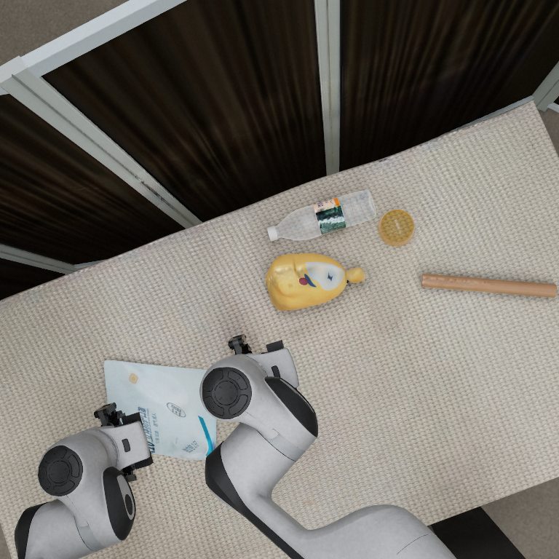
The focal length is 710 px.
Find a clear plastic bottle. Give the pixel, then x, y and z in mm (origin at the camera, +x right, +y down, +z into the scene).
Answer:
(330, 211), at (102, -137, 1430)

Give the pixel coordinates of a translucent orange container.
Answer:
[391,225]

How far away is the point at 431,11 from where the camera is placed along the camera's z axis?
3.946 ft

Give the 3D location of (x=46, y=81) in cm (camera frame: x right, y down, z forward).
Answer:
(-28.6, -24.2, 87.3)

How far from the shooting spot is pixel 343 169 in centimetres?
205.6

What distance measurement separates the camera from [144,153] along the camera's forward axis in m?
1.262

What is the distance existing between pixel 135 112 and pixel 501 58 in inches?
37.42

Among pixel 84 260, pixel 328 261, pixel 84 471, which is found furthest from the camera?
pixel 84 260

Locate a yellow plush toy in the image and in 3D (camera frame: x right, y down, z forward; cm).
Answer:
(308, 276), at (5.6, -0.5, 138.5)

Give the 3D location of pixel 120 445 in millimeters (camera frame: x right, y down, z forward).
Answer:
(-261, 273, 1170)

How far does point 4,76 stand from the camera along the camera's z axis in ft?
2.700

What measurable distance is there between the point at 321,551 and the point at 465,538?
88.7cm

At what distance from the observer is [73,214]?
1.551 metres

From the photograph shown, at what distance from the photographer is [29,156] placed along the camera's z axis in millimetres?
1121

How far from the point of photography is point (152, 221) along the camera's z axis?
1.750 meters

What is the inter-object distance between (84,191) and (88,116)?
14.45 inches

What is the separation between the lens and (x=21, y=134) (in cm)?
101.9

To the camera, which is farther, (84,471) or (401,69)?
(401,69)

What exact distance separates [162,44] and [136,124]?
21.7cm

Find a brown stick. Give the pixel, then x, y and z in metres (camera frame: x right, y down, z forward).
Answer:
(528, 287), at (0.498, 0.017, 1.422)

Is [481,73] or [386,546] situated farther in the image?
[481,73]
